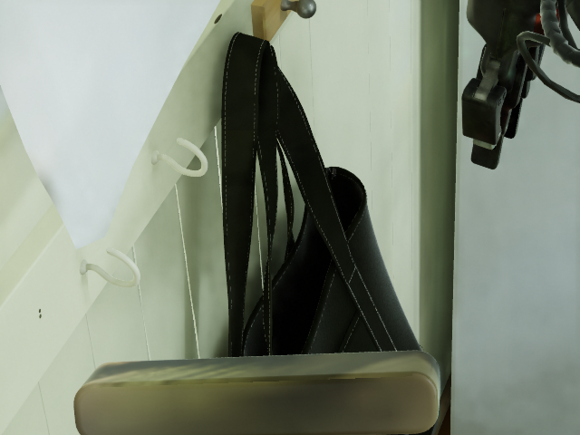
Q1. 0.8 m — is the black bag at [351, 275] closer than that to the camera? Answer in JSON.
A1. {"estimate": false}

Q2. 0.64 m — is the spot at pixel [111, 352] closer than that to the camera? Answer in JSON.
A2. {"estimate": false}

Q3. 2 m — is the spot at pixel [396, 391] closer than that to the camera? Answer in JSON.
A3. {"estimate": true}

